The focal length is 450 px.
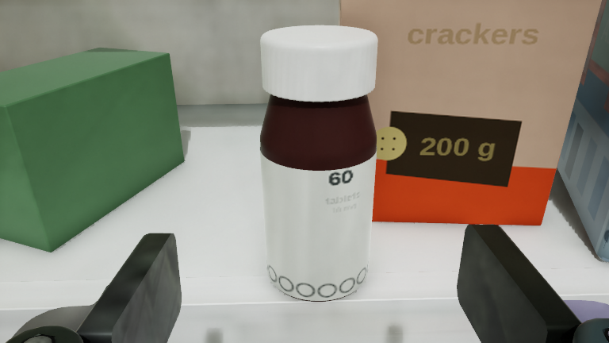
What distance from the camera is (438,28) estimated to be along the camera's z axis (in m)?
0.209

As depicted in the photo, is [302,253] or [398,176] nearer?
[302,253]

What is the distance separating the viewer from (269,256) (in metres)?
0.204

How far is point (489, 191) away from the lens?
0.245 m

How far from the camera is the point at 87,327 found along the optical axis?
7.3 cm

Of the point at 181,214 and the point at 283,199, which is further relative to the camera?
the point at 181,214

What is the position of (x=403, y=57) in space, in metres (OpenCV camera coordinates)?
(0.047, -0.055, 0.215)

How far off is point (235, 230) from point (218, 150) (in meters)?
0.116

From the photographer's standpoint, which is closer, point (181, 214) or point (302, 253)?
point (302, 253)

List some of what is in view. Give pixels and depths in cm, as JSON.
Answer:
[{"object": "small bottle", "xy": [315, 192], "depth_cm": 17.4}]

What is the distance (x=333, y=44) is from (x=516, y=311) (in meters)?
0.103

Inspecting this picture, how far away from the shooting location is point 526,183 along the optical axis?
241 mm

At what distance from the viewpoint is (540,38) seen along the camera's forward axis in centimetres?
20.8

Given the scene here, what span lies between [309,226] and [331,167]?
0.091 ft

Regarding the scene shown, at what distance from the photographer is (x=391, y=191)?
248mm

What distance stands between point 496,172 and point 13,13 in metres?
0.436

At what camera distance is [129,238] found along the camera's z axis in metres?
0.246

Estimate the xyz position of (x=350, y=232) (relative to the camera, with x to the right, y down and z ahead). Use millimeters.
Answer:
(19, 25, 186)
